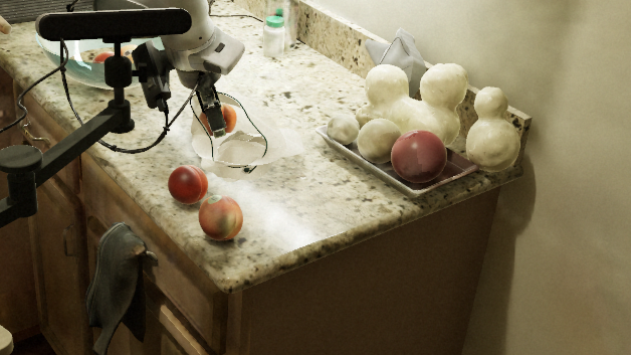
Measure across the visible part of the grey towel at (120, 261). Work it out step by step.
Physical size: about 20.4 cm
Edge pixels: (113, 335), (124, 222)
Size in pixels = sqrt((124 - 113)^2 + (335 - 222)^2) = 114 px
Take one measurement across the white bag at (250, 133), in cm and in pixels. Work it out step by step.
Physical size: about 19.0 cm
Edge pixels: (191, 139), (294, 130)
Size in pixels = sqrt((294 - 191)^2 + (139 - 130)^2) = 103 px
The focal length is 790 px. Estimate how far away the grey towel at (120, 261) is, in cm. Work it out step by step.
Depth = focal length * physical size / size in pixels = 790 * 20.4 / 114 = 141.4 cm
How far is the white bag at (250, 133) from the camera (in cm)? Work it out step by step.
Depth = focal length * physical size / size in pixels = 790 * 19.0 / 103 = 145.7 cm
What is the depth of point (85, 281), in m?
1.730
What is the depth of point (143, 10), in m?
0.937
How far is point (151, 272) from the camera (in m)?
1.386
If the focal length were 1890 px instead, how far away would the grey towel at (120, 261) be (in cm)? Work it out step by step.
Depth = focal length * physical size / size in pixels = 1890 * 20.4 / 114 = 338.2 cm
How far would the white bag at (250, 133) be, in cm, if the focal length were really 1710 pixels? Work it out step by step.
Depth = focal length * physical size / size in pixels = 1710 * 19.0 / 103 = 315.4 cm
